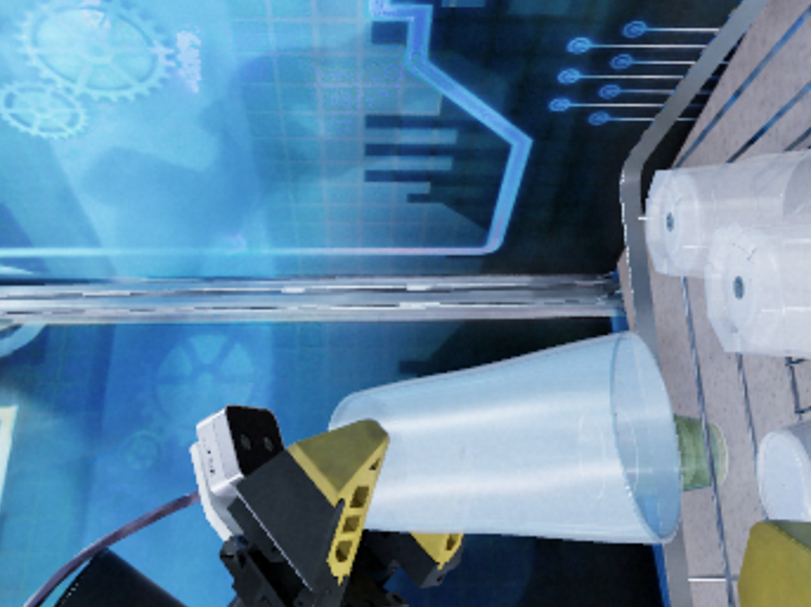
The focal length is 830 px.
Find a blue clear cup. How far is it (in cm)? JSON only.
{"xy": [615, 471], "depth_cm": 30.0}
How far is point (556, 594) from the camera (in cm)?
85.6
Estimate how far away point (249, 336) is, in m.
1.003
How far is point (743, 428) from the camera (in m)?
0.653
